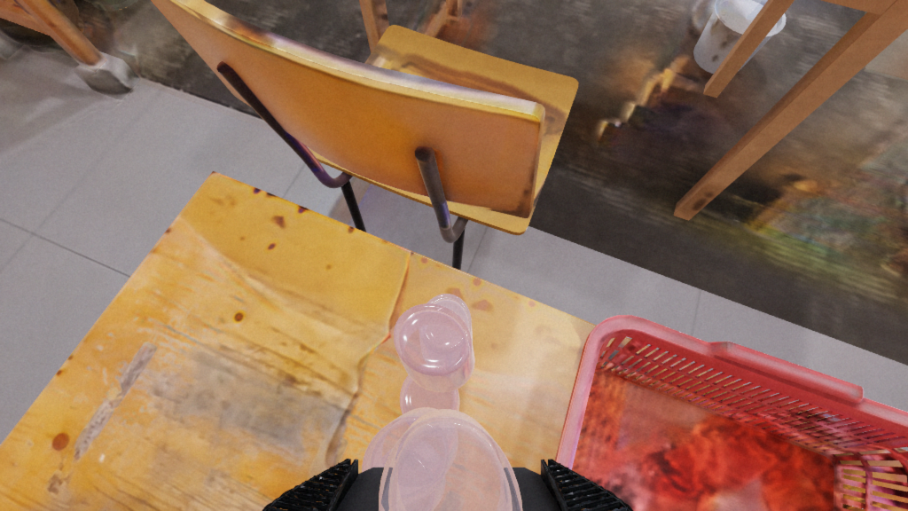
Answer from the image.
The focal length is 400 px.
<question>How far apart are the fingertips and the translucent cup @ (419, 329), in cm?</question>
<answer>Approximately 10.6 cm.</answer>
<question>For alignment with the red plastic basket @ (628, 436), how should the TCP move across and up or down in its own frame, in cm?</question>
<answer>Right by 17.7 cm; down by 9.2 cm.</answer>
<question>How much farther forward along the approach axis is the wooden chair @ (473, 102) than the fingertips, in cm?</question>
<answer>Approximately 14.7 cm.</answer>
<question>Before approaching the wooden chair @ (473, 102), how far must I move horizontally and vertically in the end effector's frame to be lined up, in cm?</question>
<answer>Right by 1.7 cm; up by 21.2 cm.</answer>
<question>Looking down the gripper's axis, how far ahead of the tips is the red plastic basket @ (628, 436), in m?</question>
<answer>Approximately 0.222 m.</answer>
